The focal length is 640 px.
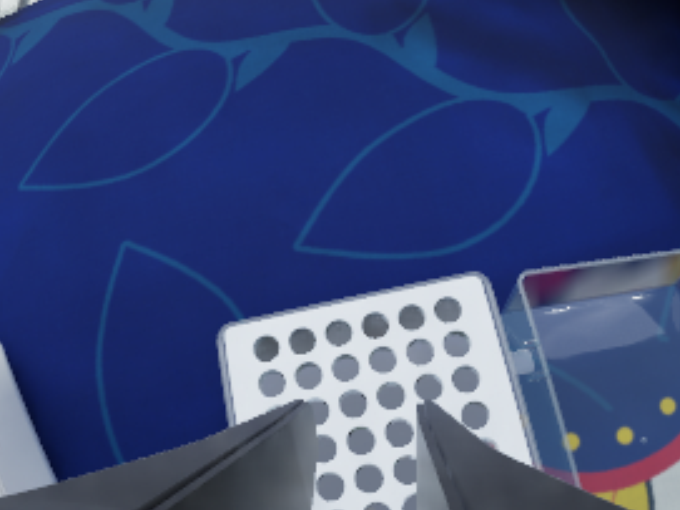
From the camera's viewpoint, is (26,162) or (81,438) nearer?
(81,438)

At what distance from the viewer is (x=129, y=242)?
27.0 centimetres

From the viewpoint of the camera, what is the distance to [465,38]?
0.303 m

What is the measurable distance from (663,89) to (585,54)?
0.043 metres

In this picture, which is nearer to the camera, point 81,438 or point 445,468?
point 445,468

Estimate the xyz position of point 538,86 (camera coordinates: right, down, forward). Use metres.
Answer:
(0.092, -0.081, 0.286)

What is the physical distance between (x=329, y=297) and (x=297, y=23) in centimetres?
15.3

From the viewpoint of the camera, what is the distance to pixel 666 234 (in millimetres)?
247

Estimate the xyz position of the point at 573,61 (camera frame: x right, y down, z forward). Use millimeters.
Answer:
(112, -98, 292)

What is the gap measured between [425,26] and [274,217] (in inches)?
5.05

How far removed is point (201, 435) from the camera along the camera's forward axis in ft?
0.756

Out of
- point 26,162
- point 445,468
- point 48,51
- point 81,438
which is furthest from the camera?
point 48,51

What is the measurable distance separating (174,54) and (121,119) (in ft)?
0.149

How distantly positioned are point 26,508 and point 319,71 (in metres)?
0.284

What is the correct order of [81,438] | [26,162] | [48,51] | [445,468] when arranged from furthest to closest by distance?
[48,51]
[26,162]
[81,438]
[445,468]

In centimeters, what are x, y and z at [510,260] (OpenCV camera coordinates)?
(6.8, 0.2, 24.9)

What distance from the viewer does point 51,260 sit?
0.271 meters

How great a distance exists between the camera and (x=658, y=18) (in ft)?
0.934

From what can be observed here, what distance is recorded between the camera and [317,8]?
0.321 m

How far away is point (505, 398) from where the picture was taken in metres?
0.167

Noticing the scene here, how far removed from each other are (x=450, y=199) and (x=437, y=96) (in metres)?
0.056

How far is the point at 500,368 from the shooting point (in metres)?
0.171
